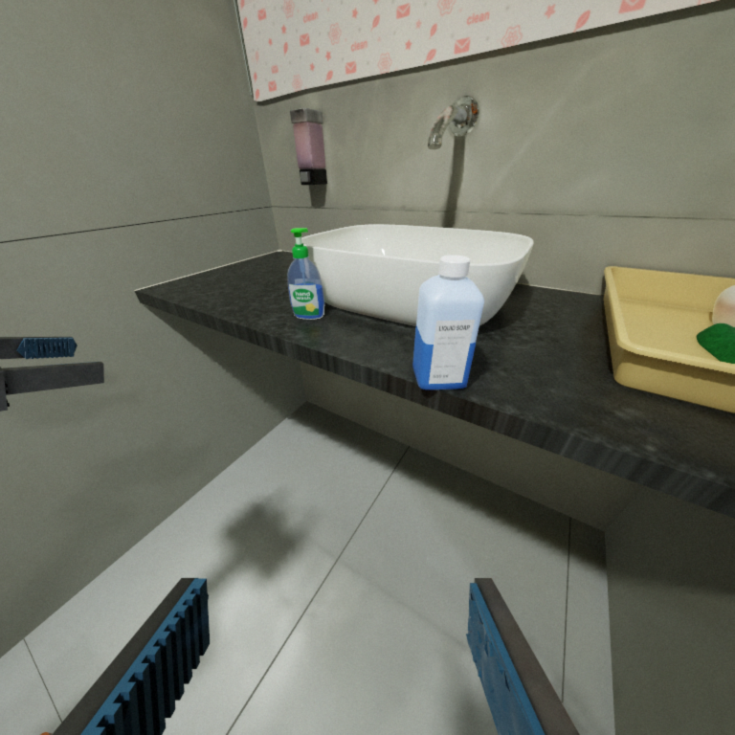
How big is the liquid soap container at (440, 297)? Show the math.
Physical size ≈ 14.3 cm
Opposite edges: (442, 389), (453, 277)
Size in the image = √((453 − 442)² + (389 − 277)²) = 113 px
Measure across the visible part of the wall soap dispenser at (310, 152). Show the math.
Physical size ≈ 7.9 cm
Opposite edges: (296, 154), (324, 152)
Size in the image = √((324 − 296)² + (154 − 152)²) = 28 px
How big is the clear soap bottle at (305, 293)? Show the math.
Physical size ≈ 11.4 cm
Opposite edges: (301, 258), (309, 318)
Size in the image = √((309 − 301)² + (318 − 258)²) = 61 px
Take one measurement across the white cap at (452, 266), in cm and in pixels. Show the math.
Physical size ≈ 3.2 cm
Opposite edges: (439, 266), (469, 266)
Size in the image = 469 − 439 = 30 px
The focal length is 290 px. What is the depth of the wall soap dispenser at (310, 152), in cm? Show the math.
Depth = focal length × physical size / size in the image = 290 × 7.9 / 28 = 81.8 cm
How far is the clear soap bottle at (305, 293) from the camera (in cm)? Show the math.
Depth = focal length × physical size / size in the image = 290 × 11.4 / 61 = 54.2 cm
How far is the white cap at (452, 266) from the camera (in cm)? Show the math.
Depth = focal length × physical size / size in the image = 290 × 3.2 / 30 = 30.9 cm
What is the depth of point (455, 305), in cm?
32.1
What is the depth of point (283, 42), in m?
0.752
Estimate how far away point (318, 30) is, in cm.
69.9
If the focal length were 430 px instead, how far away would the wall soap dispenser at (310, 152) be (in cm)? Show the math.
Depth = focal length × physical size / size in the image = 430 × 7.9 / 28 = 121.3 cm
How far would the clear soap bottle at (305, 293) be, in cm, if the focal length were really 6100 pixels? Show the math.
Depth = focal length × physical size / size in the image = 6100 × 11.4 / 61 = 1140.0 cm
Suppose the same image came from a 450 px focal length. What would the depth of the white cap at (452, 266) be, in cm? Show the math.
Depth = focal length × physical size / size in the image = 450 × 3.2 / 30 = 48.0 cm
